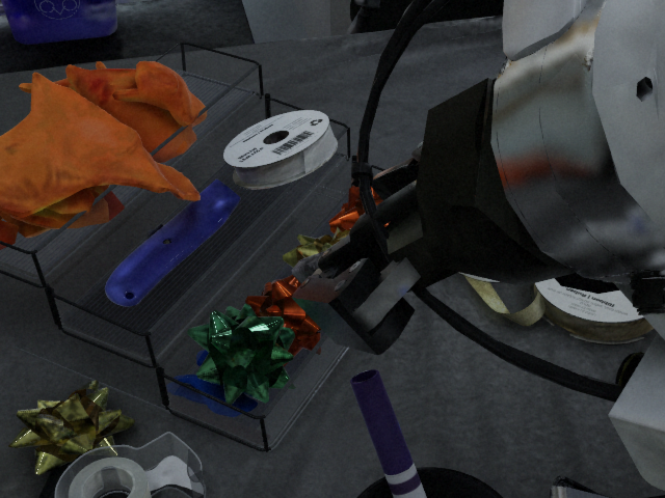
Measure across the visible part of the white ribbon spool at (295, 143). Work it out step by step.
Actual size: about 7.4 cm
Edge pixels: (234, 168), (331, 129)
Size in the image = sqrt((331 - 234)^2 + (168 - 129)^2) = 105 px
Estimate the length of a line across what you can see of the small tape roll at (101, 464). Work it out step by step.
Actual size: about 7.5 cm
Edge pixels: (67, 464), (201, 464)
Size in the image = 201 - 67 = 134 px
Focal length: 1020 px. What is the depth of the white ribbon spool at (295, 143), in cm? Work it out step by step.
Depth = focal length * actual size / size in the image = 1020 * 7.4 / 105 = 71.9 cm
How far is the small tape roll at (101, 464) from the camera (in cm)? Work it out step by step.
Depth = focal length * actual size / size in the image = 1020 * 7.5 / 134 = 57.1 cm
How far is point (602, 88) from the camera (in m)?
0.249
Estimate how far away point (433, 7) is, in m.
0.374
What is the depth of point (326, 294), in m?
0.361
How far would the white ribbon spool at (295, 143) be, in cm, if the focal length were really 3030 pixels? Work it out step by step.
Depth = focal length * actual size / size in the image = 3030 * 7.4 / 105 = 213.5 cm
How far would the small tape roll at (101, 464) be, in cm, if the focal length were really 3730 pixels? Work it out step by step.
Depth = focal length * actual size / size in the image = 3730 * 7.5 / 134 = 208.8 cm
